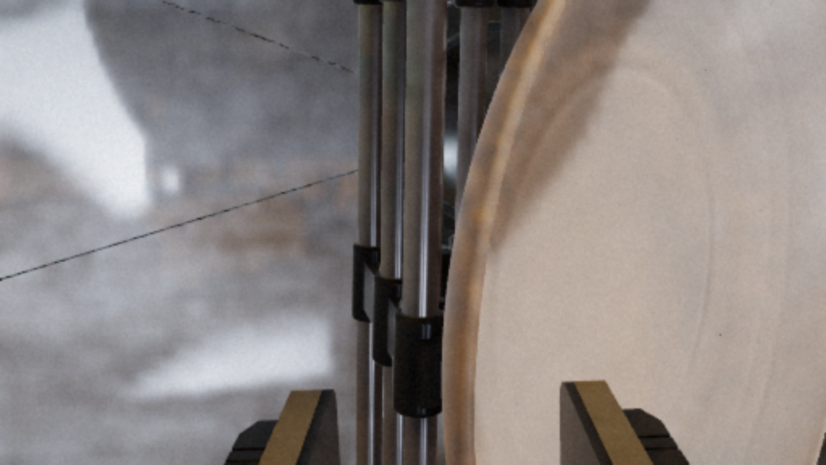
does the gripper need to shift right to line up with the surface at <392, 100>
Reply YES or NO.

NO

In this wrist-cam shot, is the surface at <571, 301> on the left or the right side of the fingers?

Right, I think.

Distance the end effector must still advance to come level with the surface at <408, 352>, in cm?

4.0cm ahead.

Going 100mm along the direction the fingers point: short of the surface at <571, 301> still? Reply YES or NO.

NO

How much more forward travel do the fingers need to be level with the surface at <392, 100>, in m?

0.069m in the pointing direction.

